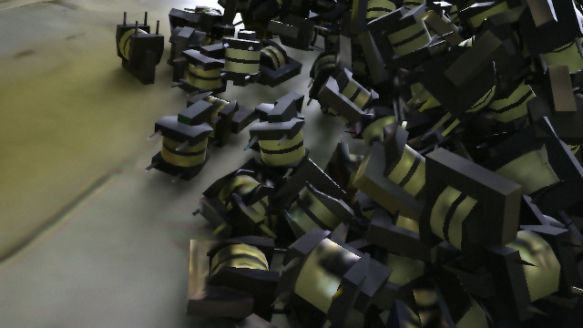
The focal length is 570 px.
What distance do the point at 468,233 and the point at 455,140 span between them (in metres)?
0.04

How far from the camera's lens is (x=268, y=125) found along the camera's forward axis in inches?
4.95

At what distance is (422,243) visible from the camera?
3.79 inches

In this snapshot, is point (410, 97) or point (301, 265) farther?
point (410, 97)

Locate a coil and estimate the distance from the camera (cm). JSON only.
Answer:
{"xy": [189, 127], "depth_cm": 12.5}

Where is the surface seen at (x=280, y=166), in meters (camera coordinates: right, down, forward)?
(-0.003, 0.001, 0.126)

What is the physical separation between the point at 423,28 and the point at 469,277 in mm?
81

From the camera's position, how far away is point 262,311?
3.73 inches

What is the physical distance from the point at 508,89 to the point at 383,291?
59 millimetres

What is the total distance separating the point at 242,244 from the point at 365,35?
0.09m

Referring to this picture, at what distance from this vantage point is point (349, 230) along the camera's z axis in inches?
4.66

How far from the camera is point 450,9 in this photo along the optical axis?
0.20 m

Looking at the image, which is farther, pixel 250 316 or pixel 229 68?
pixel 229 68

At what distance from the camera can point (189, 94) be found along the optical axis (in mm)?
164

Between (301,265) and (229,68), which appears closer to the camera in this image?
(301,265)

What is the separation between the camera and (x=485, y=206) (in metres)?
0.08

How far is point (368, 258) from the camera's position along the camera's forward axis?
0.09 meters

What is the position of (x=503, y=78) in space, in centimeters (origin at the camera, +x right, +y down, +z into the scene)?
(4.8, -1.9, 12.9)
